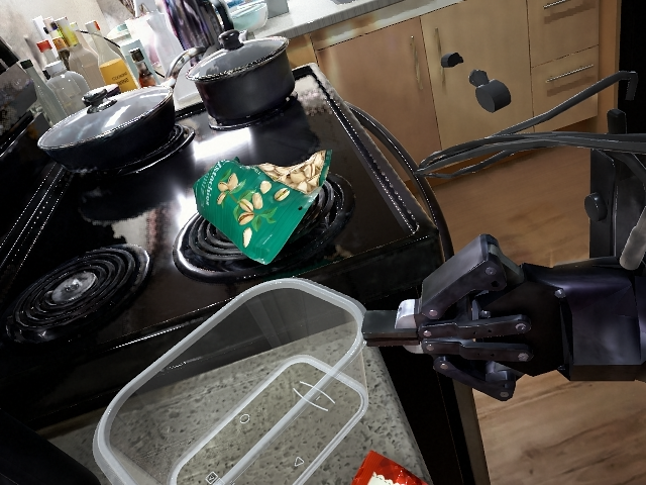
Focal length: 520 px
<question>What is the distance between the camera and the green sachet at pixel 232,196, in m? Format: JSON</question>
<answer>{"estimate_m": 0.597}</answer>
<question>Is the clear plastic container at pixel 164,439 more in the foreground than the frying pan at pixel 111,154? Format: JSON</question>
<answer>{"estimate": true}</answer>
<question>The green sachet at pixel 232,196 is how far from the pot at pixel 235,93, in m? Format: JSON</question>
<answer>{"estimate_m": 0.383}</answer>
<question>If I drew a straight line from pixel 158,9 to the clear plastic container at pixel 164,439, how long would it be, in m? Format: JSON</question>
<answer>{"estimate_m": 1.809}</answer>
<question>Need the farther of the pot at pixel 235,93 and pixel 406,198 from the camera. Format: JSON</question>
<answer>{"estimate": "pot at pixel 235,93"}</answer>
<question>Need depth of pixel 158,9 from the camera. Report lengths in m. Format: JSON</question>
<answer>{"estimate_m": 1.854}</answer>
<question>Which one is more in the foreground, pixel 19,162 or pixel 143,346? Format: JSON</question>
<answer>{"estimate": "pixel 143,346"}</answer>
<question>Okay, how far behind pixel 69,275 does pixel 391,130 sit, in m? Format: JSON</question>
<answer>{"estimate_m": 1.483}</answer>
